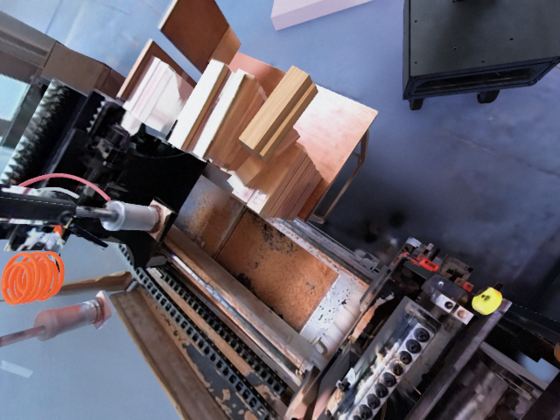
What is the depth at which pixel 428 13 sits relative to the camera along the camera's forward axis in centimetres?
101.8

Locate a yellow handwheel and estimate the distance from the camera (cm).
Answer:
(490, 300), 40.3 cm

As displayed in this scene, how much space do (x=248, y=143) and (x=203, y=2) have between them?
2.093 ft

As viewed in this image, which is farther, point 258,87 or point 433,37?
point 433,37

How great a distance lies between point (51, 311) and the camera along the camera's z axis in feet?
1.743

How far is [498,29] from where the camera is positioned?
0.927 metres

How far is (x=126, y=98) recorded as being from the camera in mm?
734

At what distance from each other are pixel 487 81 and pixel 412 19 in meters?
0.433

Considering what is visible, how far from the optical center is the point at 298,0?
1564mm

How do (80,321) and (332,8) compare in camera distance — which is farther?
(332,8)

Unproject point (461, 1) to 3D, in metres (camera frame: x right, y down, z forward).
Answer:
(0.764, -0.878, 0.982)

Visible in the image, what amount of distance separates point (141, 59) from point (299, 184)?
24.24 inches

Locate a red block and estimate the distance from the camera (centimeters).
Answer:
(426,260), 75.8 centimeters

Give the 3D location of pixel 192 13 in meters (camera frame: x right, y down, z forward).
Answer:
(-0.279, -0.623, 0.740)

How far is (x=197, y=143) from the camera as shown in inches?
18.13

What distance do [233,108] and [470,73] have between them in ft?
3.583

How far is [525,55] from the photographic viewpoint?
2.917 feet

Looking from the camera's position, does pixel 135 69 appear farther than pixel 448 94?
No

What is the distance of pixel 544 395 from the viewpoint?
0.390 m
